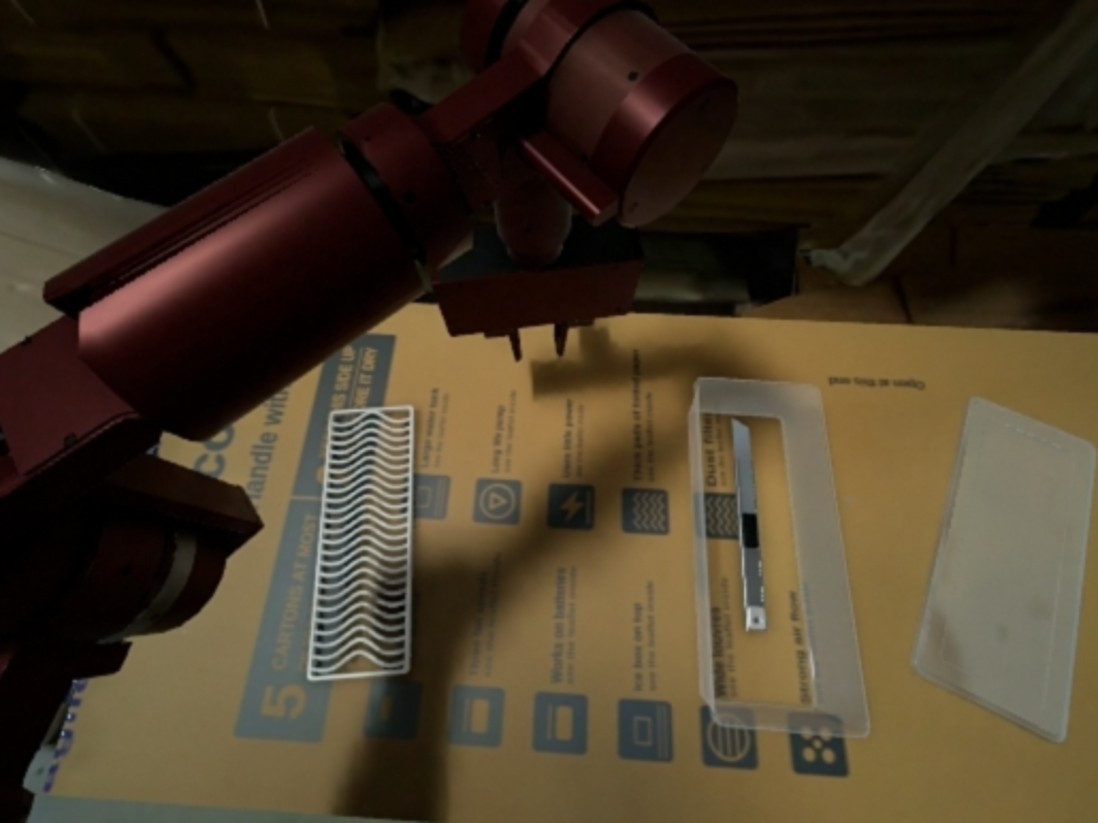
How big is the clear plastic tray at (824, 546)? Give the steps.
True size ≈ 29.2 cm
Edges: (770, 381), (785, 733)
Size in pixels = √((785 − 770)² + (733 − 381)²) = 352 px
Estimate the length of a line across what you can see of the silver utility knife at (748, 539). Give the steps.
True size ≈ 19.4 cm
Edges: (739, 422), (756, 630)
Size in pixels = √((756 − 739)² + (630 − 422)²) = 209 px
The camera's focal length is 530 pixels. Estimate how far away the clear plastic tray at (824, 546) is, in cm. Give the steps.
Depth = focal length × true size ÷ size in pixels = 530 × 29.2 ÷ 352 = 44.0 cm
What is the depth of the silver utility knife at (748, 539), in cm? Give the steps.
Depth = focal length × true size ÷ size in pixels = 530 × 19.4 ÷ 209 = 49.2 cm
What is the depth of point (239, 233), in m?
0.154
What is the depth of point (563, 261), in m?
0.349
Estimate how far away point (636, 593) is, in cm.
48.5
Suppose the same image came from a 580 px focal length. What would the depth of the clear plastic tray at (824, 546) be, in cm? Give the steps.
Depth = focal length × true size ÷ size in pixels = 580 × 29.2 ÷ 352 = 48.1 cm
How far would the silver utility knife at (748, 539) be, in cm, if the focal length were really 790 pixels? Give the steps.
Depth = focal length × true size ÷ size in pixels = 790 × 19.4 ÷ 209 = 73.3 cm
